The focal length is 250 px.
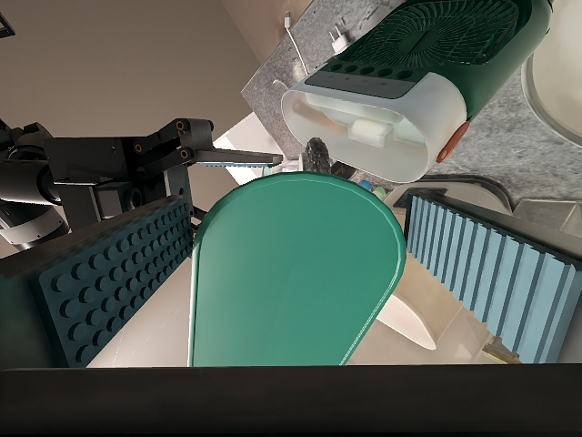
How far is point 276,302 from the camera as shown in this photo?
0.117 metres

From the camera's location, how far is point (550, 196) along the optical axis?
41.8 cm

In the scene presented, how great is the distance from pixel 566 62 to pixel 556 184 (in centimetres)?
18.2

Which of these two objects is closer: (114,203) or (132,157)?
(114,203)

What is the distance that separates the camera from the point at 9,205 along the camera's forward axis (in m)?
0.293

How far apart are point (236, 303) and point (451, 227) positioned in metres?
0.092

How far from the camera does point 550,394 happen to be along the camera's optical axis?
0.061 ft

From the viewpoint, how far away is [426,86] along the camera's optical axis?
225 mm

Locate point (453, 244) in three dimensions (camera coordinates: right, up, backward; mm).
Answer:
(44, -7, -69)

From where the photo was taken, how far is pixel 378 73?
0.857 ft

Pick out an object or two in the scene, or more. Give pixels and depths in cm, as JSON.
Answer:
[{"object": "green rounded plate", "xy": [277, 286], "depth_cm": 11.1}]

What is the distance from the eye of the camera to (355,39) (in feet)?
1.558

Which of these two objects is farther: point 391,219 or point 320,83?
point 320,83

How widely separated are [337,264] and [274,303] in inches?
1.44

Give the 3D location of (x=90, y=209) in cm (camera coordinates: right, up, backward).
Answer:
(-18.7, 0.8, -23.6)

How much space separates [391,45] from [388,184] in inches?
16.31

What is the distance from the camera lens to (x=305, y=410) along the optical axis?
0.061 feet

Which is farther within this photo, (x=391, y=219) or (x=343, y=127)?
(x=343, y=127)
